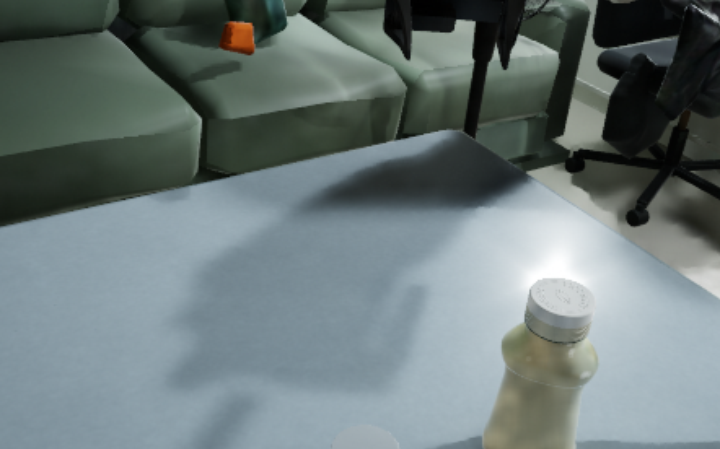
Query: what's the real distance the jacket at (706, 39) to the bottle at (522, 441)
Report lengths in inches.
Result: 71.3 inches.
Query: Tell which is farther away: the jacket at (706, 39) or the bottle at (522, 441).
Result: The jacket.
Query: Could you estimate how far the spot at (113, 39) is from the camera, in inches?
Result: 86.7 inches.
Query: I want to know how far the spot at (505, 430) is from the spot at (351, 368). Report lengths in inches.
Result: 5.6 inches.
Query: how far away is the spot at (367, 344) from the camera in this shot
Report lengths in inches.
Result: 25.9 inches.
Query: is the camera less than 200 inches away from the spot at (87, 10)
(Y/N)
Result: Y.
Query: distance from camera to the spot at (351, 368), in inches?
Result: 24.9 inches.
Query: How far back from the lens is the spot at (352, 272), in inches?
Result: 29.1 inches.
